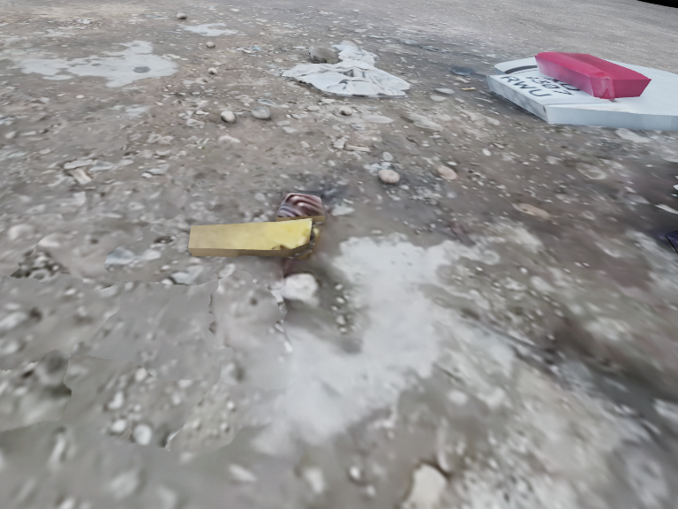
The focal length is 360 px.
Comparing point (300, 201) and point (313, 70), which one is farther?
point (313, 70)

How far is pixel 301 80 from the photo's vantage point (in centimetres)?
69.4

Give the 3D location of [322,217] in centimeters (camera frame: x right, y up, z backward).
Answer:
(-2.1, 4.0, -38.5)

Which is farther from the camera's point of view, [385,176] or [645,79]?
[645,79]

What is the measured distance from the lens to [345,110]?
600mm

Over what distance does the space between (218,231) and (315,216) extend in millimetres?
103

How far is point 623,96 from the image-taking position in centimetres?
76.0

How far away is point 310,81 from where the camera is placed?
694 mm

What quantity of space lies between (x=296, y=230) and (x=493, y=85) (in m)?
0.676

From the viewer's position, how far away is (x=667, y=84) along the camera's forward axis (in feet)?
2.896

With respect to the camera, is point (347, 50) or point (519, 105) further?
point (347, 50)

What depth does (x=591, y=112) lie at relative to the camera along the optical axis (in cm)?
71.5

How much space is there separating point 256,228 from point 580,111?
0.693 m

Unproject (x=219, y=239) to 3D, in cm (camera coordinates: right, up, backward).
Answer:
(-11.6, 1.5, -33.0)

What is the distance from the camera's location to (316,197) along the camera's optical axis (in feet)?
1.323

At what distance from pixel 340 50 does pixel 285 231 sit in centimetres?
74.2

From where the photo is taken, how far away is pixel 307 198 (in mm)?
393

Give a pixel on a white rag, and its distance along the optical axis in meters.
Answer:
(346, 74), 0.724 meters
